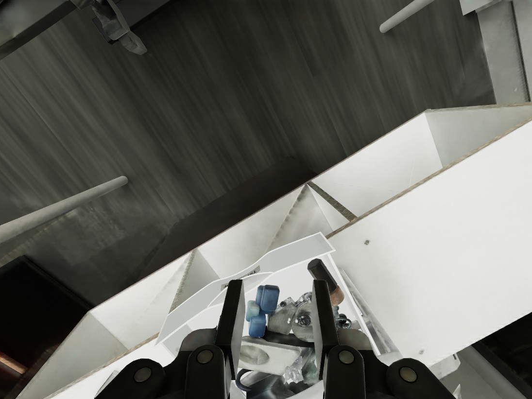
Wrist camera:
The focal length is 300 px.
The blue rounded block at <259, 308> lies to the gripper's left.
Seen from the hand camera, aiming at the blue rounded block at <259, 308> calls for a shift down.
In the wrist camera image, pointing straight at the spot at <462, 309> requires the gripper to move down.
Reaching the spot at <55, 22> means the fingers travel two hundred fifty-seven millimetres left, one hundred twenty-eight millimetres up and three hundred eight millimetres forward.
